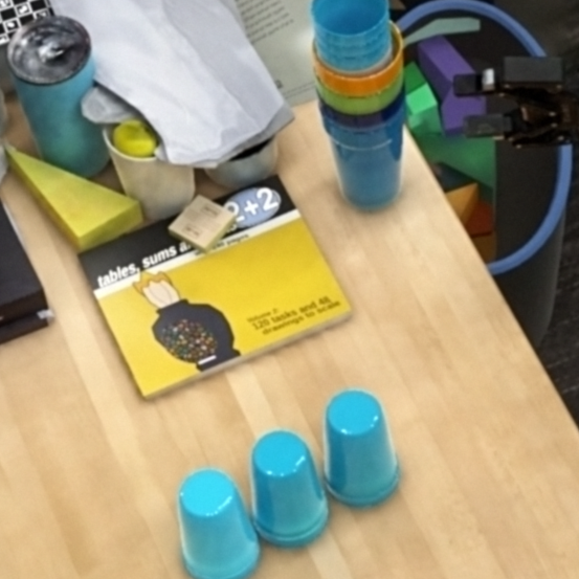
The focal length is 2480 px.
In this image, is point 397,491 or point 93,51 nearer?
point 397,491

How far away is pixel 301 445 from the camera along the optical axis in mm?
2281

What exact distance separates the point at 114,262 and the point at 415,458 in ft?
1.26

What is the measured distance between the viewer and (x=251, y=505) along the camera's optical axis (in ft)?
7.76

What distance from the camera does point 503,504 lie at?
2.36m

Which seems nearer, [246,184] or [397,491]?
[397,491]

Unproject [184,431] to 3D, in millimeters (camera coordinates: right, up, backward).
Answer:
(-103, -140, -2438)

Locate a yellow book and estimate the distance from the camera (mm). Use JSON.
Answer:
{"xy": [147, 291], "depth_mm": 2520}

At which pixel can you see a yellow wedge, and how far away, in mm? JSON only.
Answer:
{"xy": [92, 221], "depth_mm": 2544}

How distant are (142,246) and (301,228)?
0.539 ft

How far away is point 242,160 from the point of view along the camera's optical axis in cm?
255.0

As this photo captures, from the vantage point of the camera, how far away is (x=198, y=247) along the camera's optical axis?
2538mm

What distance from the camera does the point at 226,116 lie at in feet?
8.30

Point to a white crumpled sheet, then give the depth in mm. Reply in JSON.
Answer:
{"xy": [141, 39], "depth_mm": 2571}

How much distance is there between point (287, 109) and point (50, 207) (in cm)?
26.6

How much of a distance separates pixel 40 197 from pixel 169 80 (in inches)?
7.41

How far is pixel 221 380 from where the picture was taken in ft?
8.09

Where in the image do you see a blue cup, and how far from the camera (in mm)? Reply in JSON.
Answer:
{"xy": [357, 4], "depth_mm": 2393}

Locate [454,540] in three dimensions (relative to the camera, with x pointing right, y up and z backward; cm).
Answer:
(15.6, -23.7, -234.6)

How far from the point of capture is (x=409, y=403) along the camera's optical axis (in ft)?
7.98
